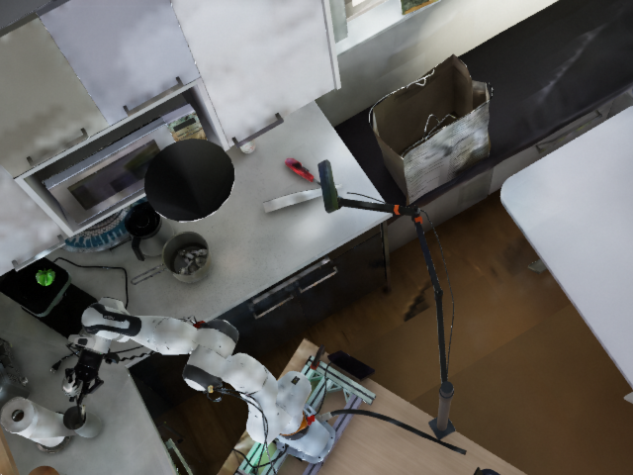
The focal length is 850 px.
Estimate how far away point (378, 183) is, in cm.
368.5
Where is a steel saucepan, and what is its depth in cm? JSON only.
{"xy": [173, 242], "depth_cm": 313.0}
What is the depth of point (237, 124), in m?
2.674
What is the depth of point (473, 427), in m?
3.708
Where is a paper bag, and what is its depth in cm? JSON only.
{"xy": [445, 99], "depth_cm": 358.9}
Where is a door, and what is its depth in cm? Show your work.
Position in the image: (146, 38)
Edge pixels: (73, 69), (174, 12)
Apparent span = sqrt((174 - 73)^2 + (69 - 12)^2) = 116 px
Real span: about 28.4 cm
Distance from the camera = focal length * real span / apparent span = 850 * 28.4 / 116 = 208.1 cm
